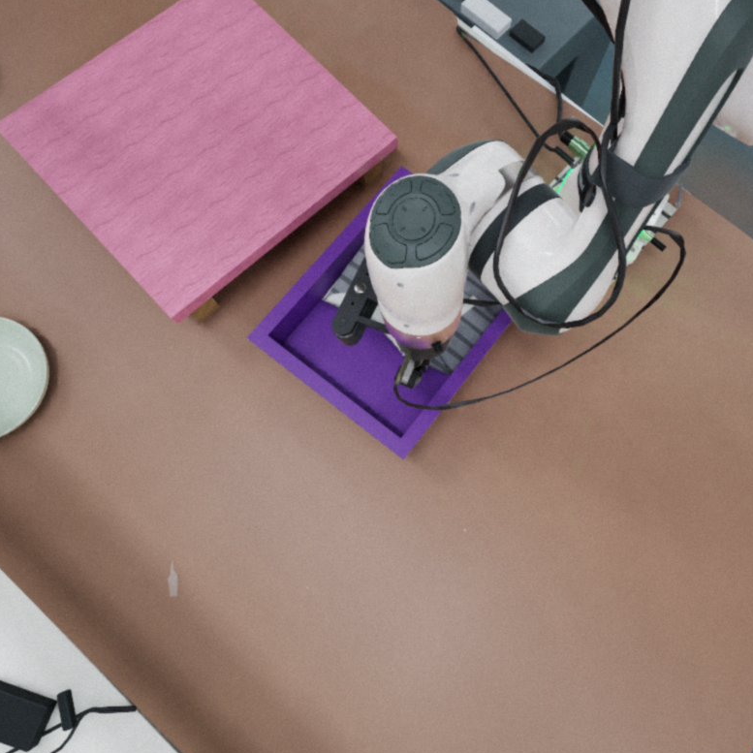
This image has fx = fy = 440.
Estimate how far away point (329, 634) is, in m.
0.65
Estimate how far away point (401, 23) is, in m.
0.83
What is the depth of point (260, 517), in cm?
67.1
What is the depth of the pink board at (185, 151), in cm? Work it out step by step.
True span: about 44.4 cm
Edge pixels: (95, 235), (301, 45)
Span in pixels = sqrt((301 - 95)^2 + (235 - 45)^2) = 280 px
Distance from the camera = focal length * true span / span in pixels = 440 * 44.4 / 280 = 69.8 cm
